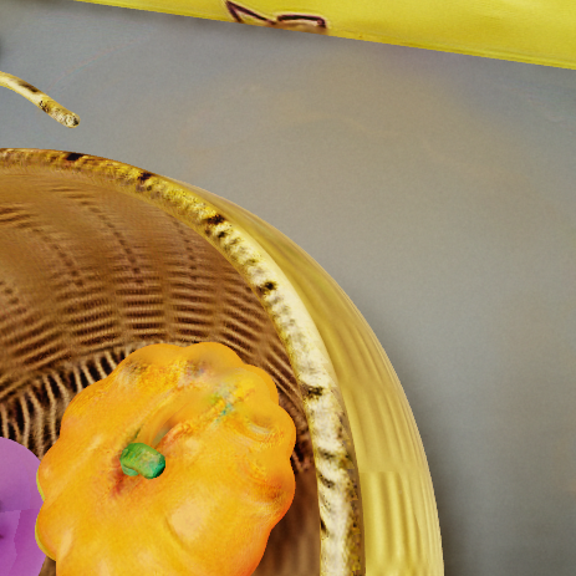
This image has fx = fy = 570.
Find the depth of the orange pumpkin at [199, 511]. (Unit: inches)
7.6 inches
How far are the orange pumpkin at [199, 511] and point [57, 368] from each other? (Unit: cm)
12.3 centimetres
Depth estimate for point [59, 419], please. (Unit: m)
0.281 metres
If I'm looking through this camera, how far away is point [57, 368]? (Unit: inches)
11.3 inches
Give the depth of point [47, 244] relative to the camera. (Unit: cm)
25.0 centimetres
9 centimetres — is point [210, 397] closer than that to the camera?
nope
